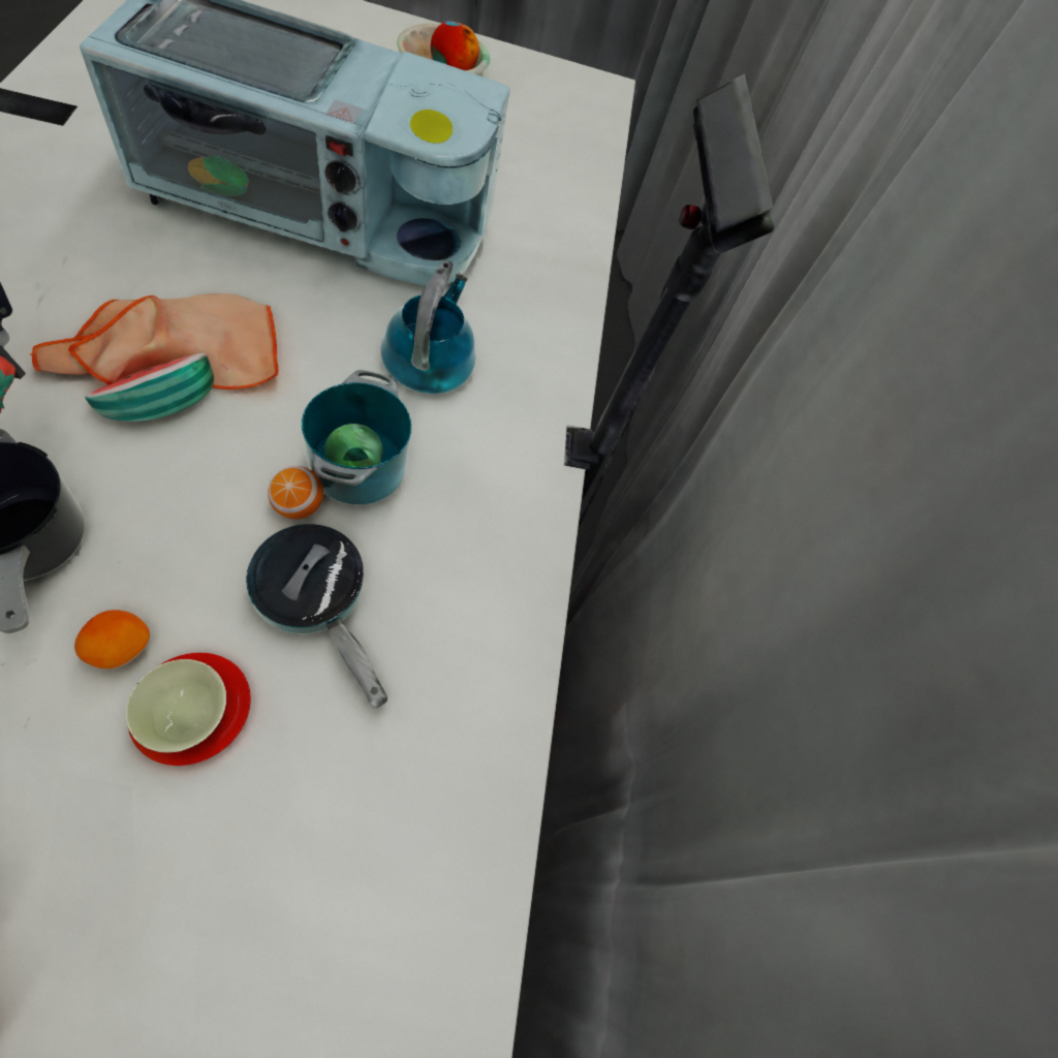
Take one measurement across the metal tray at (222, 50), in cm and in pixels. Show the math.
Real size ≈ 23.2 cm
Edge pixels: (140, 9), (336, 72)
Size in the image = √((336 − 140)² + (72 − 9)²) = 206 px
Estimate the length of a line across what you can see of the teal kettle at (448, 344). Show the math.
Real size ≈ 11.5 cm
Edge pixels: (406, 303), (474, 368)
Size in the image = √((474 − 406)² + (368 − 303)²) = 94 px
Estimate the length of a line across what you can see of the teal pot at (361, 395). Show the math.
Real size ≈ 13.9 cm
Edge pixels: (347, 378), (371, 503)
Size in the image = √((371 − 347)² + (503 − 378)²) = 127 px
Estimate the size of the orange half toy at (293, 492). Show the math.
Real size ≈ 5.7 cm
Edge pixels: (267, 492), (323, 492)
Size in the image = 323 − 267 = 56 px
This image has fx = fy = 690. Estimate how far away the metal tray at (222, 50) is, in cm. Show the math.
Distance = focal length × real size / size in the image = 690 × 23.2 / 206 = 77.7 cm
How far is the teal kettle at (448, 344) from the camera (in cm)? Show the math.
Distance = focal length × real size / size in the image = 690 × 11.5 / 94 = 84.4 cm
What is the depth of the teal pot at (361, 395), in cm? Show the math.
Distance = focal length × real size / size in the image = 690 × 13.9 / 127 = 75.5 cm
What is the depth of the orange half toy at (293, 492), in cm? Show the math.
Distance = focal length × real size / size in the image = 690 × 5.7 / 56 = 70.2 cm
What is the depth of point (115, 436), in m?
0.763
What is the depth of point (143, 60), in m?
0.760
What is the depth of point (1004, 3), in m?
0.412
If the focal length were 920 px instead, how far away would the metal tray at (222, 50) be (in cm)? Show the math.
Distance = focal length × real size / size in the image = 920 × 23.2 / 206 = 103.6 cm
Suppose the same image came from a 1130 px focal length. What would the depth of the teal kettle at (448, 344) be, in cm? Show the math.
Distance = focal length × real size / size in the image = 1130 × 11.5 / 94 = 138.2 cm
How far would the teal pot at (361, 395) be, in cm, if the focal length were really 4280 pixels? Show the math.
Distance = focal length × real size / size in the image = 4280 × 13.9 / 127 = 468.4 cm
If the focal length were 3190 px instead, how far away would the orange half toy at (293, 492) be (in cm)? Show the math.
Distance = focal length × real size / size in the image = 3190 × 5.7 / 56 = 324.7 cm
